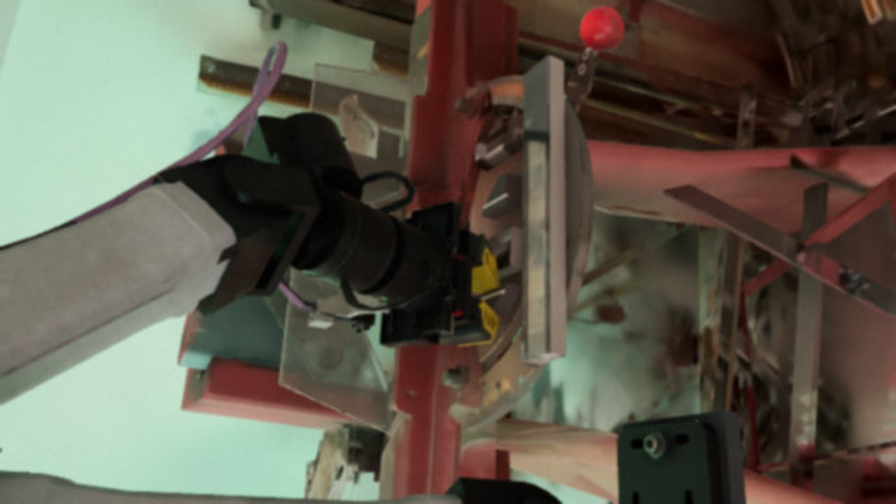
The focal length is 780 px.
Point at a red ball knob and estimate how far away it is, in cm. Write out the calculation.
Position in the image: (608, 32)
Endpoints: (565, 91), (614, 8)
Size in the image = sqrt((614 - 565)^2 + (91 - 8)^2) = 96 px
Real size ≈ 8.7 cm
Depth = focal length * real size / size in the image = 780 * 8.7 / 96 = 70.7 cm
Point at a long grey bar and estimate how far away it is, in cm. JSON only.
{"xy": [546, 209], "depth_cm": 60.2}
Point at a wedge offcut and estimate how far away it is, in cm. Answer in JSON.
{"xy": [500, 198], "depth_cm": 66.3}
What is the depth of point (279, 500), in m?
0.328
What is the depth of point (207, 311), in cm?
44.7
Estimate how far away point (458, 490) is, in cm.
36.9
